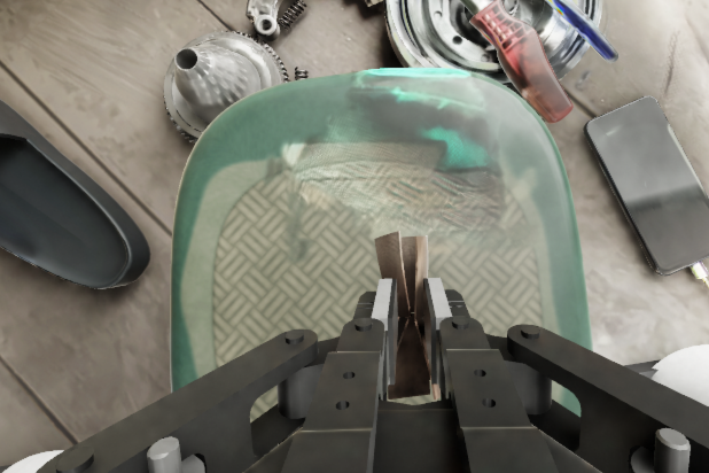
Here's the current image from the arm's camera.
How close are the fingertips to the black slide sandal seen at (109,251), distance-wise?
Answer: 30.1 cm.
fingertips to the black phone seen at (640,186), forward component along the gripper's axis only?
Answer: 19.5 cm.
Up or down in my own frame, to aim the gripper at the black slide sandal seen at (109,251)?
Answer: Down.
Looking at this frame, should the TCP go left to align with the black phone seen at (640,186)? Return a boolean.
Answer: False
